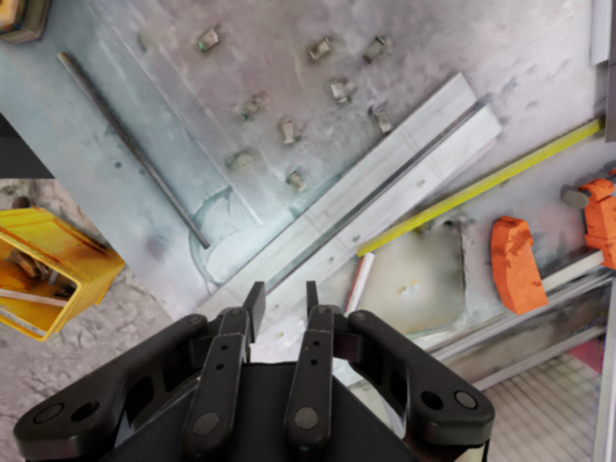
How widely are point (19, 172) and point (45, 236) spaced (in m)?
0.673

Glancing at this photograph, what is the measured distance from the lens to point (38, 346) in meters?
1.187

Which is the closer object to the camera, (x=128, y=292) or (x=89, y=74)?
(x=89, y=74)

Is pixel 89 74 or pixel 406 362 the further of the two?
pixel 89 74

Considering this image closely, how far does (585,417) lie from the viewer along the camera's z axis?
1.029 m

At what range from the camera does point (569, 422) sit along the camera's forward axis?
3.416ft

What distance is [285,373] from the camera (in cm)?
7.8

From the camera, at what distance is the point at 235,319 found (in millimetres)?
106

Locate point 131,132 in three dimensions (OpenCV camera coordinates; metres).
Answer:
(-0.143, -0.080, 0.179)

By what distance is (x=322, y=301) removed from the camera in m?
0.219

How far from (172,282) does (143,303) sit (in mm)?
1222

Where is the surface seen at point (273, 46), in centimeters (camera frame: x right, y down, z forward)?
(-2.6, -13.9, 16.7)

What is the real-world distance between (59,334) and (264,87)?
5.751ft

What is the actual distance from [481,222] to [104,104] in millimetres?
331

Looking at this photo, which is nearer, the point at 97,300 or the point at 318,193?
the point at 318,193

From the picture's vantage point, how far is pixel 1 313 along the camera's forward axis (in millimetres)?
1134

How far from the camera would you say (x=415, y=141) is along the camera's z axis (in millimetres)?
176
